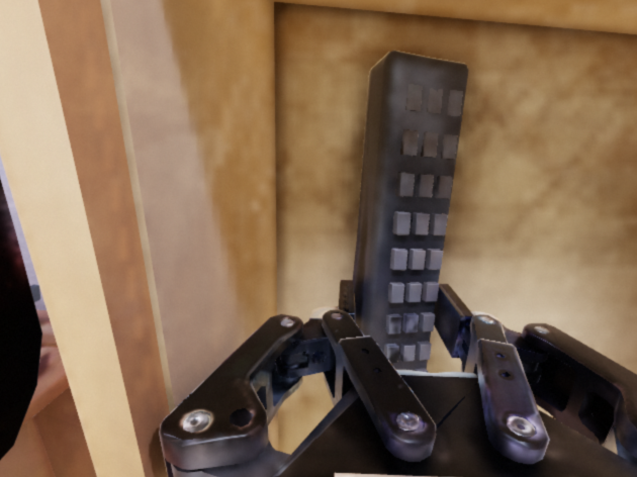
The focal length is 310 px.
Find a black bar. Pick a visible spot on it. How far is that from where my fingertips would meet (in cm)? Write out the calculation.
Where the fingertips would meet: at (393, 297), depth ≈ 17.1 cm
Black bar: at (395, 121), depth ≈ 12.7 cm
Forward = object depth - fingertip depth = 12.7 - 17.1 = -4.4 cm
Right of the fingertips ≈ -0.4 cm
Down from the fingertips ≈ -7.5 cm
Straight-line distance = √(forward² + right² + down²) = √((-4.4)² + (-0.4)² + (-7.5)²) = 8.7 cm
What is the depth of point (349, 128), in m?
0.161
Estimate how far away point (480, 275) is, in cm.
18.9
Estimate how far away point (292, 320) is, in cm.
11.7
